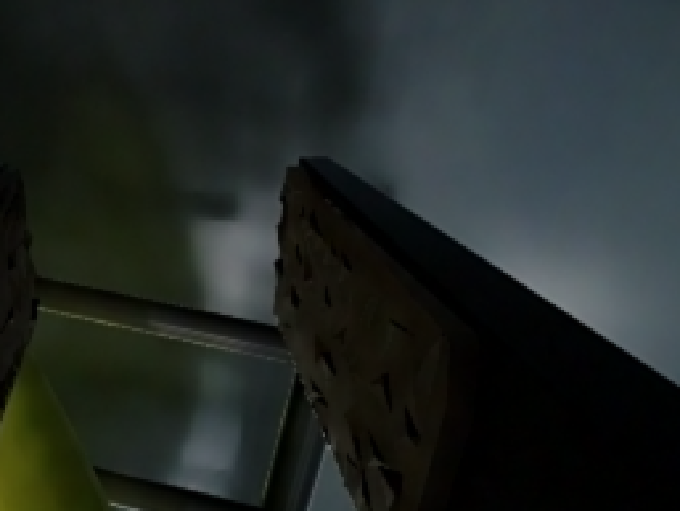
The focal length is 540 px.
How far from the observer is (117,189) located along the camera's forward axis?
32.7 cm

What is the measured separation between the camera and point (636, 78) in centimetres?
37.0

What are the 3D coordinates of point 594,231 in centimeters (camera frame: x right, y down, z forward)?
(13.1, -1.6, 39.3)

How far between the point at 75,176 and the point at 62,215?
29 mm

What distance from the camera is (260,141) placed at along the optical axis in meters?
0.338

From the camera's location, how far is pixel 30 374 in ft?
0.455

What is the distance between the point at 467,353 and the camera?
0.131ft

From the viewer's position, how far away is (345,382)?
57 millimetres

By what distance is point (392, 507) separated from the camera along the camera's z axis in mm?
47

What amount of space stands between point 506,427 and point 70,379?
392mm

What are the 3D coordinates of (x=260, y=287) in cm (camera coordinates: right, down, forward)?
(-6.1, 2.0, 36.5)

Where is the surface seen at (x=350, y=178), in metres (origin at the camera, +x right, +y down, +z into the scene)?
(-0.001, -0.010, 0.070)

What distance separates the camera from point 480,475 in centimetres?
4.1

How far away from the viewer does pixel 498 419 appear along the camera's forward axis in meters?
0.039
